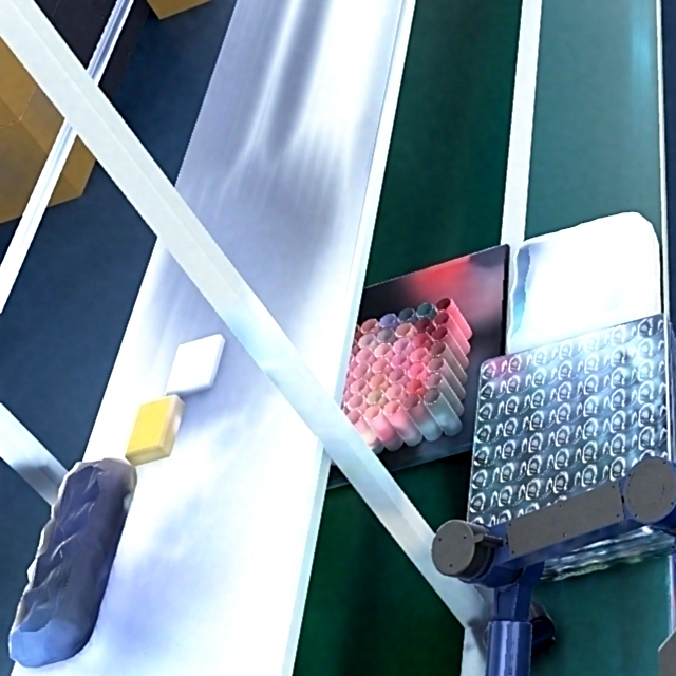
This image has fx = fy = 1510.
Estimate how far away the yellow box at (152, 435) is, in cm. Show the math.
Real span ≈ 11.1 cm
Edge pixels: (144, 463), (164, 397)
Span in the image = √((164 − 144)² + (463 − 397)²) = 69 px
Distance = focal length × real span / span in the image = 1510 × 11.1 / 69 = 242.9 cm
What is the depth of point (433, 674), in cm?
247.1
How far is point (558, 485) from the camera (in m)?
2.476
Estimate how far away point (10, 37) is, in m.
1.706
